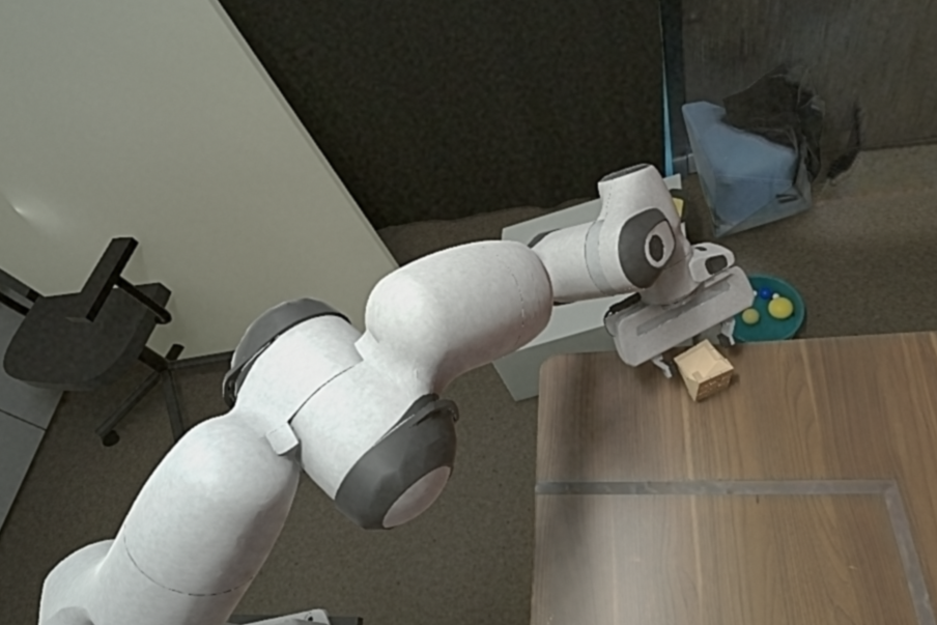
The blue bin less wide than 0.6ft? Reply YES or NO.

NO

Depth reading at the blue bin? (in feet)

5.7ft

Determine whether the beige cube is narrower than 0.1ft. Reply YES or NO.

NO

